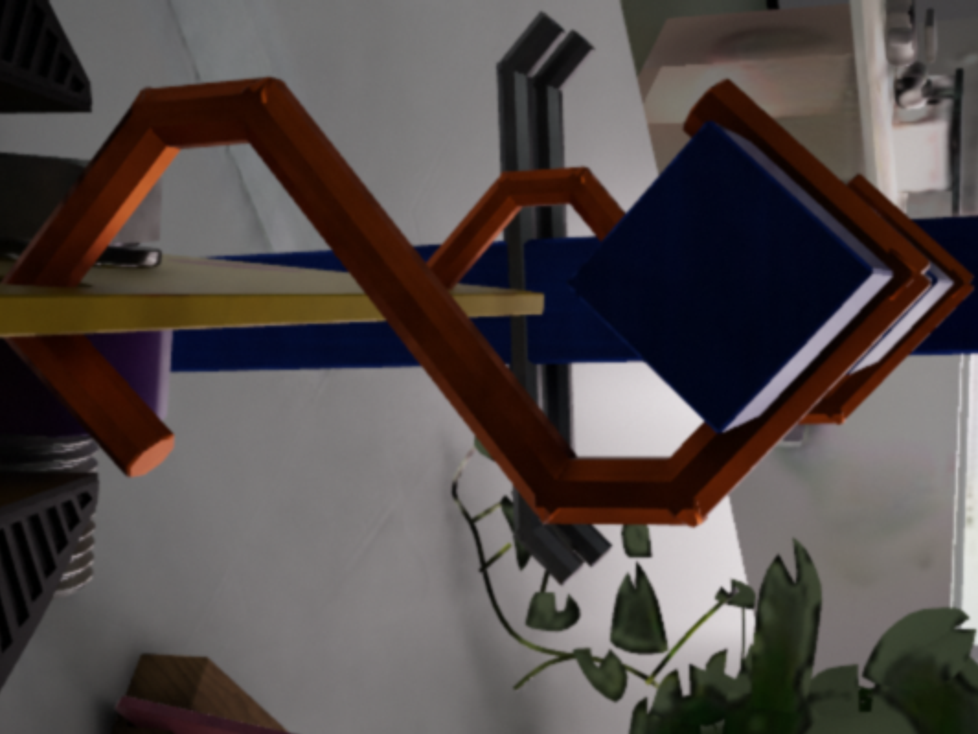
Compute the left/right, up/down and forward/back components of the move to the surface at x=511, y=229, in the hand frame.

6.4 cm to the right, 1.5 cm up, 10.8 cm forward.

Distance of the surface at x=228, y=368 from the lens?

33.2 cm.

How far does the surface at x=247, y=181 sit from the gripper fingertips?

39.9 cm.

